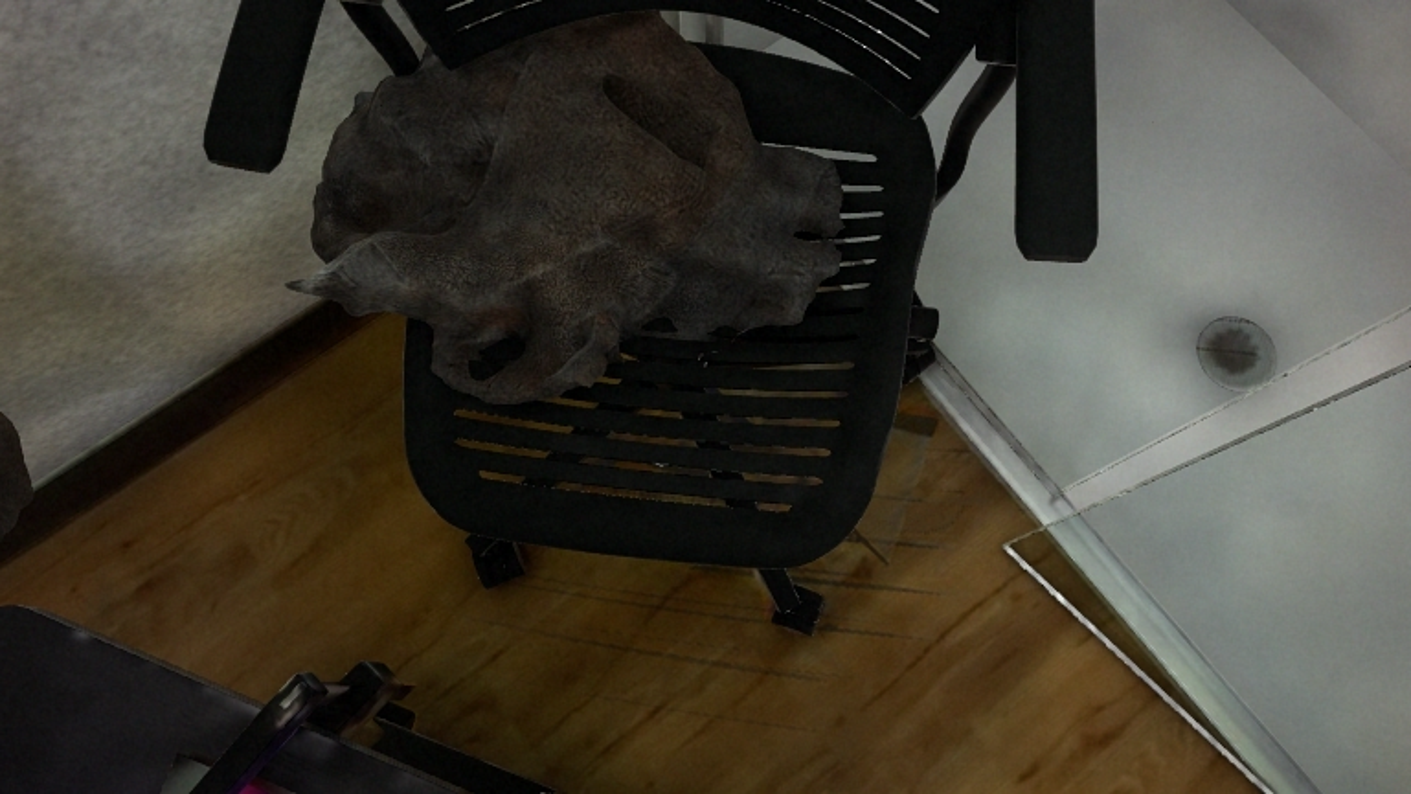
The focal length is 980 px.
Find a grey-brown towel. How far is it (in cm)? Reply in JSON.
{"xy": [625, 182], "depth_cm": 75.0}
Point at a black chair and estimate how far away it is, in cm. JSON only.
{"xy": [1057, 203], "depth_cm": 63.0}
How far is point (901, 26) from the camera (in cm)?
75.1
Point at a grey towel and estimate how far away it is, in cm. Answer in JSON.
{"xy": [653, 287], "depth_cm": 84.5}
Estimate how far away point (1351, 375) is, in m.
1.317
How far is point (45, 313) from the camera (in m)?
0.957
